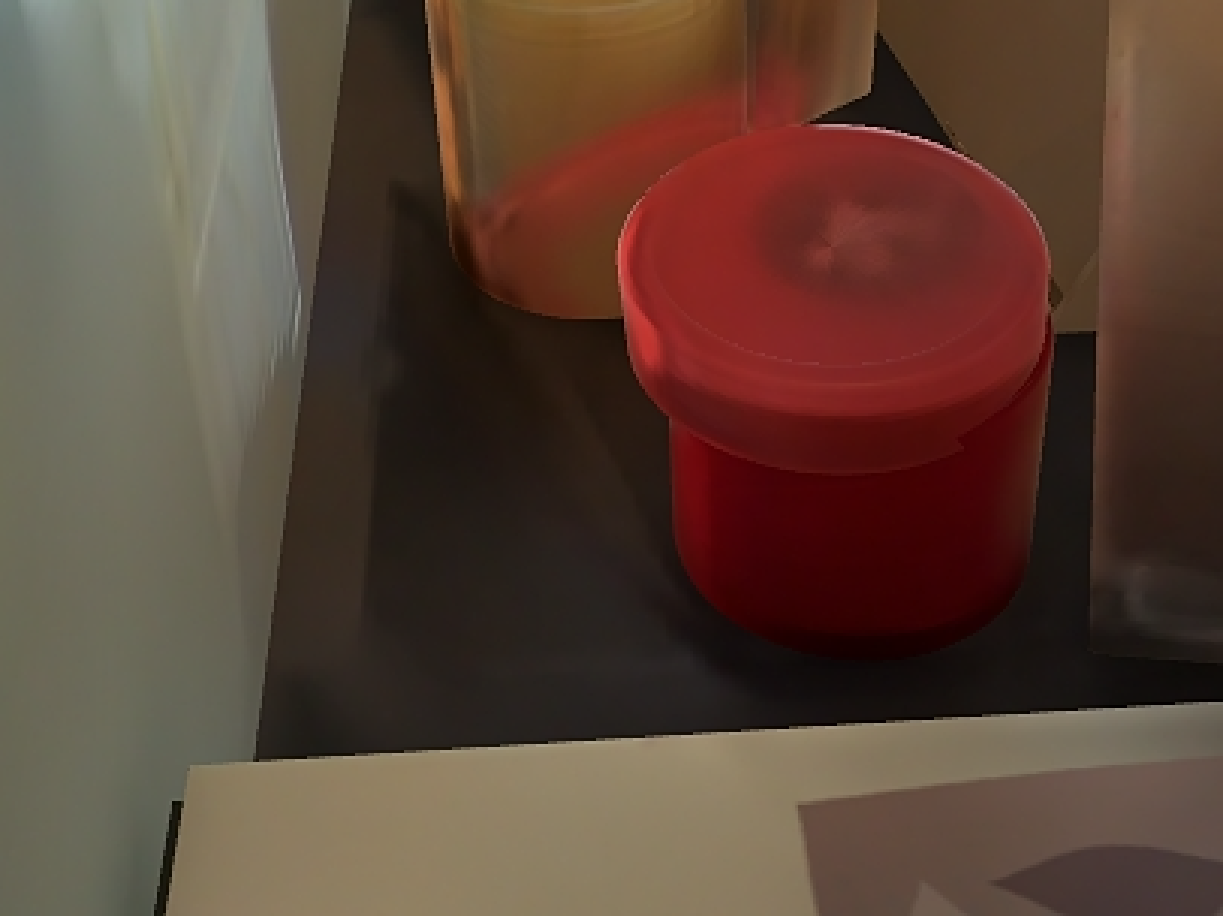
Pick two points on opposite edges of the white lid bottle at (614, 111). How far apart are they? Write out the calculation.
Real span ~ 7.1 cm
Endpoints: (437, 124), (746, 103)
Span in pixels = sqrt((746 - 437)**2 + (124 - 103)**2) = 310 px
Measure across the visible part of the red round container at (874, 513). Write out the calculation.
Real span ~ 7.4 cm
Endpoints: (687, 570), (1039, 464)
Span in pixels = sqrt((1039 - 687)**2 + (570 - 464)**2) = 368 px
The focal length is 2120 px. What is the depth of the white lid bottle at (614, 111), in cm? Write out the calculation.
Depth = focal length * real span / span in pixels = 2120 * 7.1 / 310 = 48.6 cm
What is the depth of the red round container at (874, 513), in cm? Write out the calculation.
Depth = focal length * real span / span in pixels = 2120 * 7.4 / 368 = 42.6 cm
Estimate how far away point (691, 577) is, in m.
0.43
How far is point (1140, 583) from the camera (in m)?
0.41
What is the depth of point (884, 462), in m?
0.38
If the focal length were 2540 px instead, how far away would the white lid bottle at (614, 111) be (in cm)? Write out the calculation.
Depth = focal length * real span / span in pixels = 2540 * 7.1 / 310 = 58.2 cm
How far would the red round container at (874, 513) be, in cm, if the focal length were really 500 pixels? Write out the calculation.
Depth = focal length * real span / span in pixels = 500 * 7.4 / 368 = 10.1 cm
